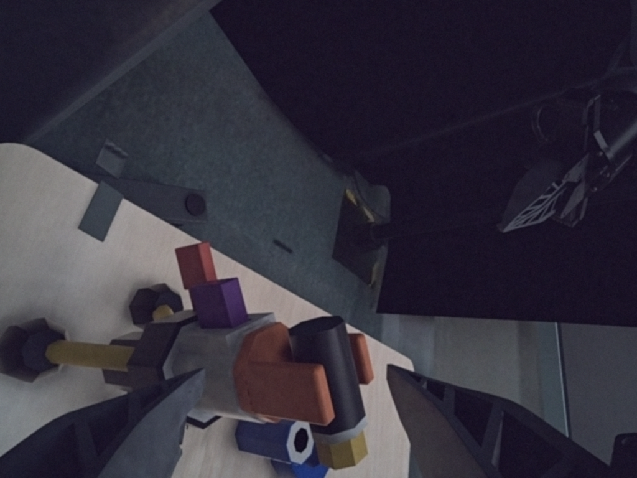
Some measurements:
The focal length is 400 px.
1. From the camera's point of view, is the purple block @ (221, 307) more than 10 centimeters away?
Yes
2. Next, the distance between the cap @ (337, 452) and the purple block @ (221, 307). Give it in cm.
7.9 centimeters
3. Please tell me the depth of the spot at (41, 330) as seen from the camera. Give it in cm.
23.0 centimeters
